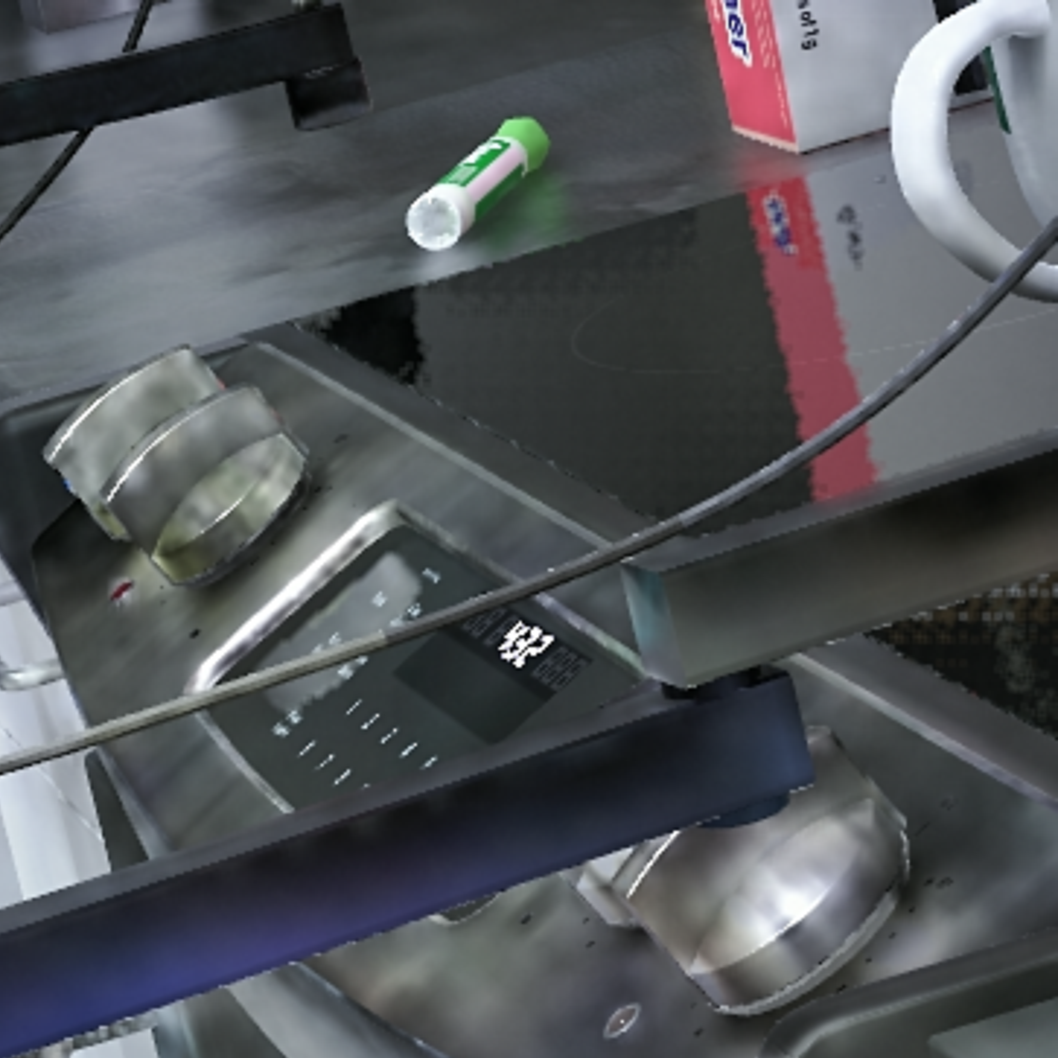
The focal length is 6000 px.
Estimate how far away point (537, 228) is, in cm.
192.7
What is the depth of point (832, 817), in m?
1.176
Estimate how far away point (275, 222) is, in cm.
205.7
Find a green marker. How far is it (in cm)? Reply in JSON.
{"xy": [461, 211], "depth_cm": 192.9}
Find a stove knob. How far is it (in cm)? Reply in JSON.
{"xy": [214, 456], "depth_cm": 165.3}
